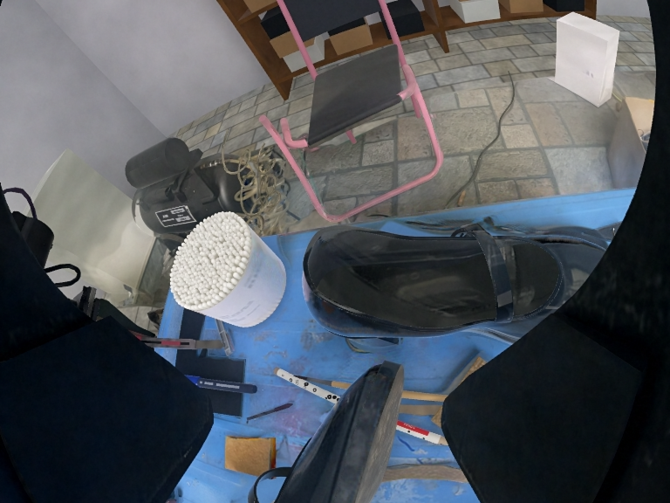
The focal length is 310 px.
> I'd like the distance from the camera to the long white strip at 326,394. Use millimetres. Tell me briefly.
Somewhere near 242 mm.
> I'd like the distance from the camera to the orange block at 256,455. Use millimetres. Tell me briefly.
Somewhere near 234 mm.
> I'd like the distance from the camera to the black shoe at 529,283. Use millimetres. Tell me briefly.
Somewhere near 213 mm.
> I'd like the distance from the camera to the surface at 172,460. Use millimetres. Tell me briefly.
Somewhere near 57 mm.
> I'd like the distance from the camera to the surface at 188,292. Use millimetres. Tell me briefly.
Somewhere near 260 mm.
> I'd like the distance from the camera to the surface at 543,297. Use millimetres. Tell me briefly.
Somewhere near 203 mm.
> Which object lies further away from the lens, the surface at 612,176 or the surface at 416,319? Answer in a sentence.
It's the surface at 612,176.
